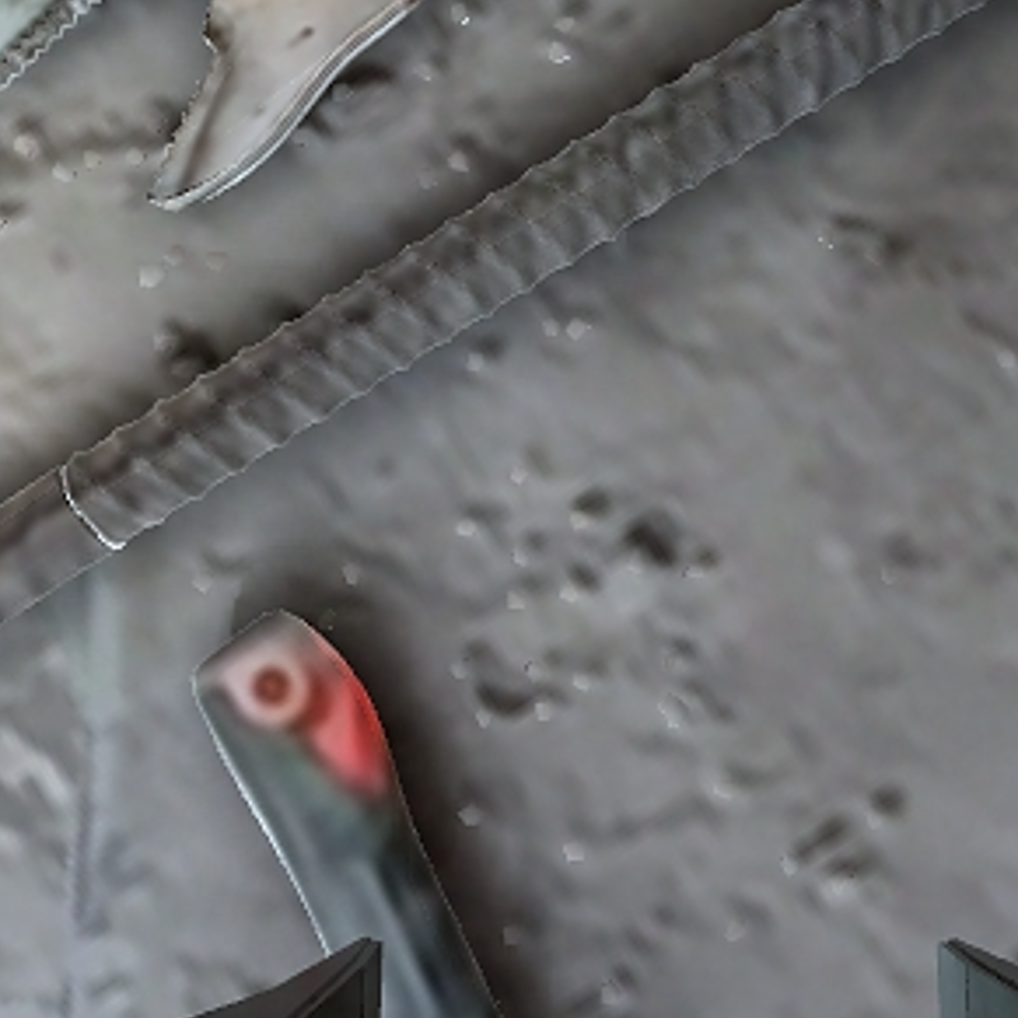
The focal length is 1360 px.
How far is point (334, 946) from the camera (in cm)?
23.9
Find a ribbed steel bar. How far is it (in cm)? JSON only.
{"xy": [204, 453], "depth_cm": 24.3}
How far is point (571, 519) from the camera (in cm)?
25.8
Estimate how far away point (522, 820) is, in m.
0.26
